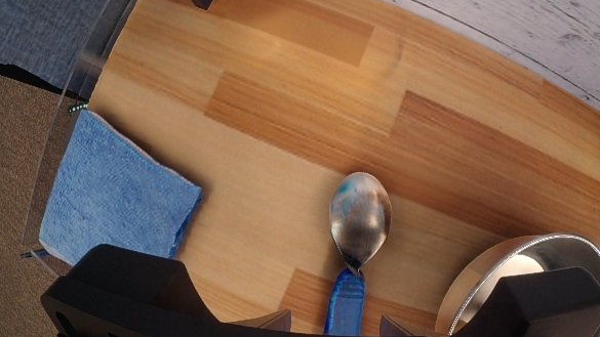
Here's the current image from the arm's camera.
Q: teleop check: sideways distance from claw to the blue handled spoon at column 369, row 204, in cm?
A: 1.5 centimeters to the right
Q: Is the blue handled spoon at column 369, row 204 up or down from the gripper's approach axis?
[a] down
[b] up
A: [b]
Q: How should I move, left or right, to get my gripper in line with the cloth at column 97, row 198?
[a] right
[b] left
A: [b]
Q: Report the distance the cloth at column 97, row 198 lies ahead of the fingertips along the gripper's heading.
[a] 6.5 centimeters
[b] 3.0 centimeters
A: [b]
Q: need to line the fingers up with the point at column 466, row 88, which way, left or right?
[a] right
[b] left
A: [a]
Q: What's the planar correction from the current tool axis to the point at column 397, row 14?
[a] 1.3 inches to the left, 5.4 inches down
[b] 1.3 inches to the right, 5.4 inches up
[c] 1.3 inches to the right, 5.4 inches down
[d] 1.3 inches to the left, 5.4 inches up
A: [b]
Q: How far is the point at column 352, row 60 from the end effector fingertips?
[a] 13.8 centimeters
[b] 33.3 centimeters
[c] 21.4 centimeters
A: [a]
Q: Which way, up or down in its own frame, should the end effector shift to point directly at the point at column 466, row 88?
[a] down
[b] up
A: [b]
